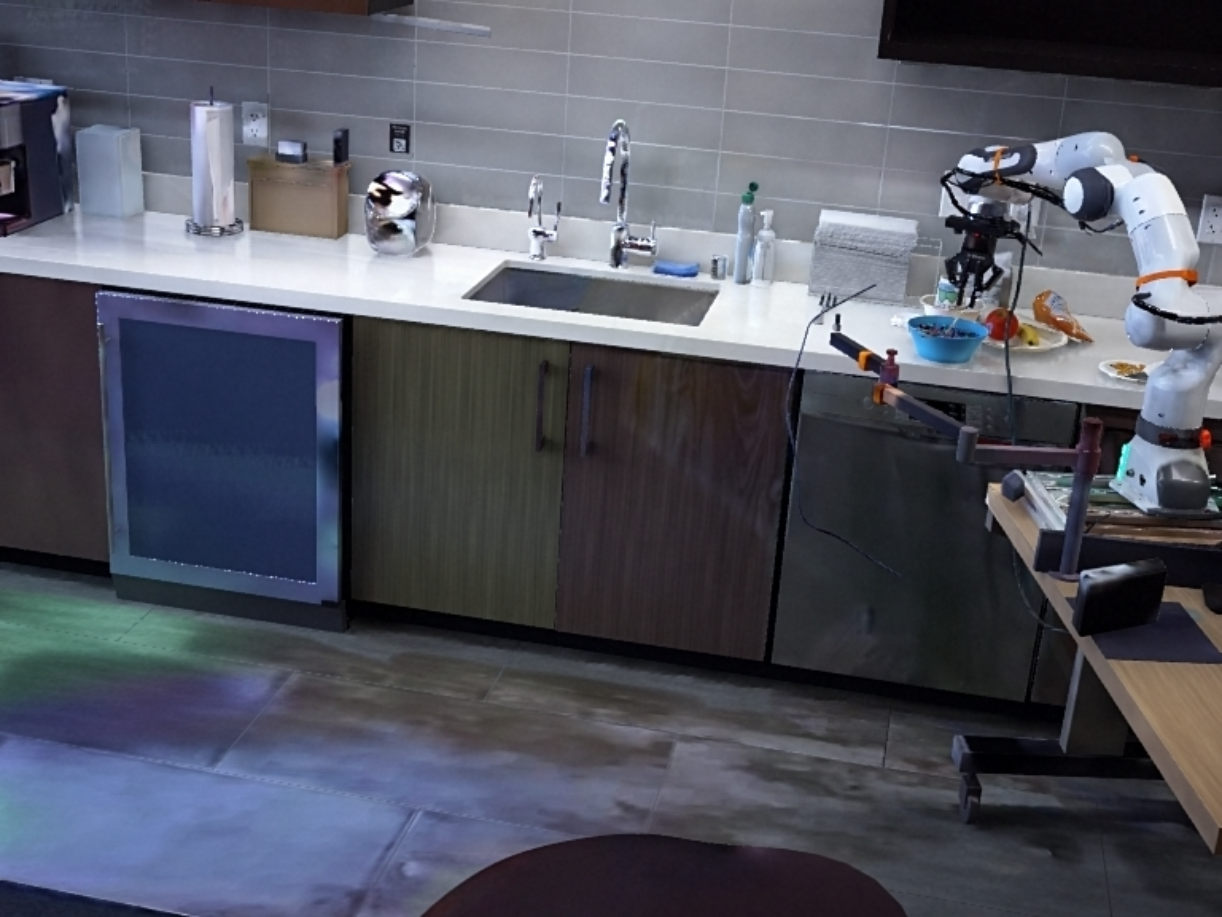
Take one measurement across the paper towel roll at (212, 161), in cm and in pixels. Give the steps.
Actual size ~ 30.9 cm
Edge pixels: (211, 105), (214, 226)
Apparent size = sqrt((214 - 211)**2 + (226 - 105)**2) = 121 px
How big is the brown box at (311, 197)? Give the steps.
Actual size ~ 26.0 cm
Edge pixels: (248, 191), (348, 201)
Apparent size = sqrt((348 - 248)**2 + (201 - 191)**2) = 100 px
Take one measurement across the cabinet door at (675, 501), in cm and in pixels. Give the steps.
Actual size ~ 50.7 cm
Edge pixels: (563, 489), (779, 513)
Apparent size = sqrt((779 - 563)**2 + (513 - 489)**2) = 217 px
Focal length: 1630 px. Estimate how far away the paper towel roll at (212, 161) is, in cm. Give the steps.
Distance from the camera = focal length * actual size / apparent size = 1630 * 30.9 / 121 = 416.3 cm
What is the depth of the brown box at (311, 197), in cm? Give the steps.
Distance from the camera = focal length * actual size / apparent size = 1630 * 26.0 / 100 = 423.8 cm
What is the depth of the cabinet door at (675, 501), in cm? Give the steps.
Distance from the camera = focal length * actual size / apparent size = 1630 * 50.7 / 217 = 380.8 cm
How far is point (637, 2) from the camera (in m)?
3.994
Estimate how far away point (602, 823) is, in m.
3.343
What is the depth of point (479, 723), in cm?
368.8
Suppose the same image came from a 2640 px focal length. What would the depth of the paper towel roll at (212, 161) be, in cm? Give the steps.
Distance from the camera = focal length * actual size / apparent size = 2640 * 30.9 / 121 = 674.2 cm
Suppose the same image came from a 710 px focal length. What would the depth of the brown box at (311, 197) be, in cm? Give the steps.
Distance from the camera = focal length * actual size / apparent size = 710 * 26.0 / 100 = 184.6 cm
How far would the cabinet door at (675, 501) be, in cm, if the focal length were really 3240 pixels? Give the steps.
Distance from the camera = focal length * actual size / apparent size = 3240 * 50.7 / 217 = 757.0 cm
